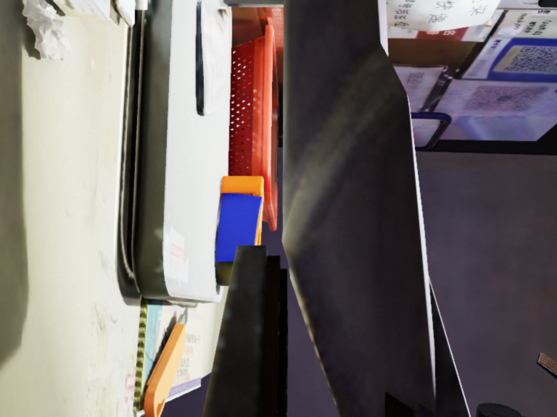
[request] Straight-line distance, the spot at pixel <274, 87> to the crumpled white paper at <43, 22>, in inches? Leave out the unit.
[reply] 42.2
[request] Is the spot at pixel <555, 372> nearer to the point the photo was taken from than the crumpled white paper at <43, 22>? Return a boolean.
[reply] False
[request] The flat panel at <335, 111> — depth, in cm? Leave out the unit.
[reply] 10.2
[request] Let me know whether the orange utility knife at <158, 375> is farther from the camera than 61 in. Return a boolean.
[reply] False
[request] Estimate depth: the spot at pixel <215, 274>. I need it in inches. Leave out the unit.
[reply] 36.0
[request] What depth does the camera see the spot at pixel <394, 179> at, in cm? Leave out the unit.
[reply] 8.6
